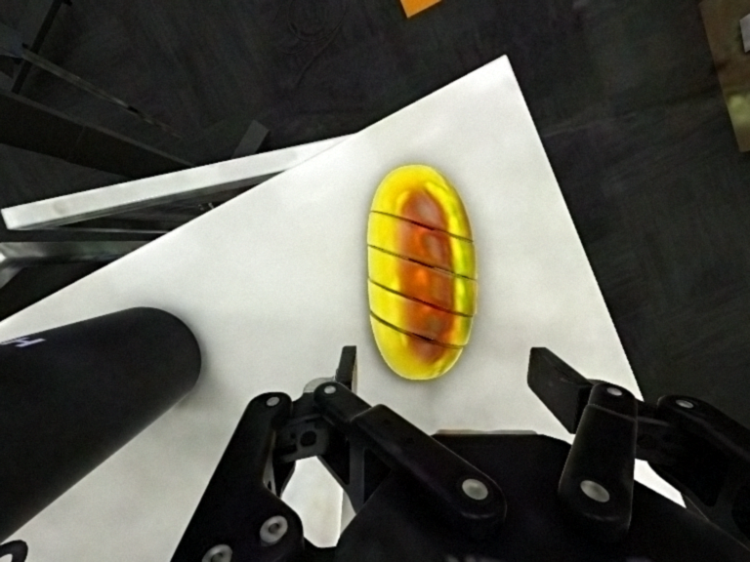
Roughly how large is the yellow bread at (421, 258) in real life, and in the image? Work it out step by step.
Actual size ≈ 15.0 cm
Opposite edges: (420, 164), (424, 379)
Apparent size = √((424 − 420)² + (379 − 164)²) = 215 px
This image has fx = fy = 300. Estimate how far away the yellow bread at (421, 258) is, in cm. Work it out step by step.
Distance from the camera = focal length × actual size / apparent size = 300 × 15.0 / 215 = 20.9 cm
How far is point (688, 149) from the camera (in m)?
1.222
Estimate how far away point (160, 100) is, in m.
1.190
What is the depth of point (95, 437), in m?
0.147
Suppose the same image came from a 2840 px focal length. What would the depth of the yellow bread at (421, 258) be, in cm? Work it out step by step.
Distance from the camera = focal length × actual size / apparent size = 2840 × 15.0 / 215 = 198.1 cm
